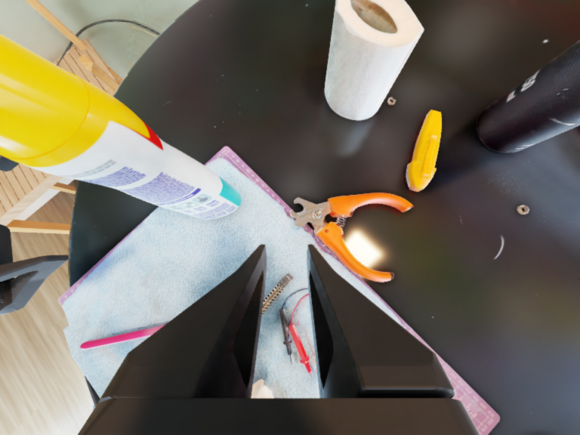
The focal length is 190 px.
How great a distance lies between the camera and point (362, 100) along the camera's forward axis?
0.754ft

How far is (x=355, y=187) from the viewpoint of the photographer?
25.4 cm

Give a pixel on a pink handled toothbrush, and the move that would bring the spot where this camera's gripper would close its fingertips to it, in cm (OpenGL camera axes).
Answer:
(87,345), offset (-23.7, -13.0, -11.2)

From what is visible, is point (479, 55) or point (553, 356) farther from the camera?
point (479, 55)

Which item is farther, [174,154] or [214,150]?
[214,150]

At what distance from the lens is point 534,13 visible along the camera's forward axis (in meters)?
0.275

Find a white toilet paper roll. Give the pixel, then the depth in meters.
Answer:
[366, 38], 0.169 meters

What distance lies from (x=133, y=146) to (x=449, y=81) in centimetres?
37.7

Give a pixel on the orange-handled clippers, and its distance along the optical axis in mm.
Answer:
(337, 205), 239 mm

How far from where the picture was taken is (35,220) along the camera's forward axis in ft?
3.614

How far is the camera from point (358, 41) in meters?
0.173

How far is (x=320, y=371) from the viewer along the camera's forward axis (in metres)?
0.081

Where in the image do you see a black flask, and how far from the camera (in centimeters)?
(550,100), 18.1 centimeters

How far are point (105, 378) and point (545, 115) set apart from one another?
55.8 cm

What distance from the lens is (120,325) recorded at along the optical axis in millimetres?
241

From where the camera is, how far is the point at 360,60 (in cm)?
18.7

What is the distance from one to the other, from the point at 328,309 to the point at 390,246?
0.211 m

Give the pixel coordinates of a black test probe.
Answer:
(286,337)

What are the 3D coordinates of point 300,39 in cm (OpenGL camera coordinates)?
(1.6, 26.7, -29.1)

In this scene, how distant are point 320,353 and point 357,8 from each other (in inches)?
11.02

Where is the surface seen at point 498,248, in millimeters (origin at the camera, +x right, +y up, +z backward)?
(251, -37, -234)

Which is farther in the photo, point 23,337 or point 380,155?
point 23,337
